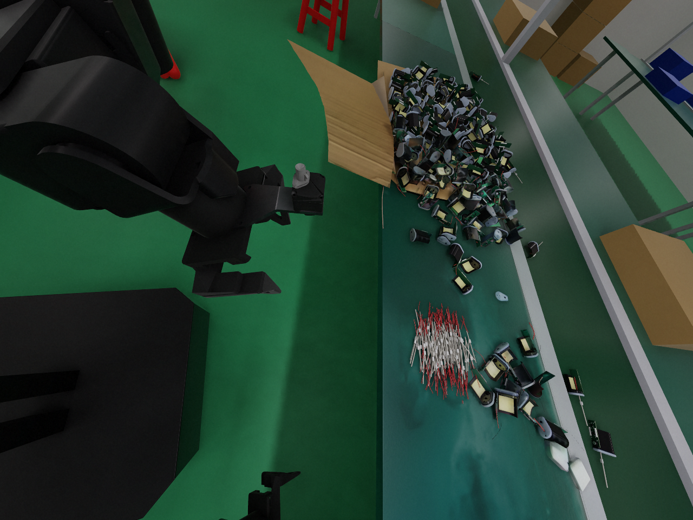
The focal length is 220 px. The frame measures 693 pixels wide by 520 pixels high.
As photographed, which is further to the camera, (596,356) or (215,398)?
(215,398)

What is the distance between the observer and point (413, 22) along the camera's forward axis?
1078 mm

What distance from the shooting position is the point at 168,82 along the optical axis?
4.695 feet

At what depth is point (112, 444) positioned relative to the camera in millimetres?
582

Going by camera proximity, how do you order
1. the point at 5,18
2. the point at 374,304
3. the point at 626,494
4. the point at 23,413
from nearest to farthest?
the point at 5,18, the point at 626,494, the point at 23,413, the point at 374,304

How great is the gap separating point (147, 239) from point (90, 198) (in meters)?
1.19

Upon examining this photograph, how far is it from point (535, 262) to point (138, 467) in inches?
49.10

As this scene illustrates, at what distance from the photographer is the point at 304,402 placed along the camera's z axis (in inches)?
37.64

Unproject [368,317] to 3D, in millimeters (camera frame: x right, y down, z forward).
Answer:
(121, 317, 1192)

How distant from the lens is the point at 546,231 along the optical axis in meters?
0.72

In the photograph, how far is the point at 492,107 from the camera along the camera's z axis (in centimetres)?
98.8

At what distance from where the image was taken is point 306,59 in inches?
20.25

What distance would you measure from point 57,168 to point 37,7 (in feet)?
0.50

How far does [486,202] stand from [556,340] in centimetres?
39.3

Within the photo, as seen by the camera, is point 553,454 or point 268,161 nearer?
point 553,454

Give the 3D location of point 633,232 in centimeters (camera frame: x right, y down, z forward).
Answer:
(93.1, -9.0, 70.3)

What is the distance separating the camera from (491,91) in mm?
1061
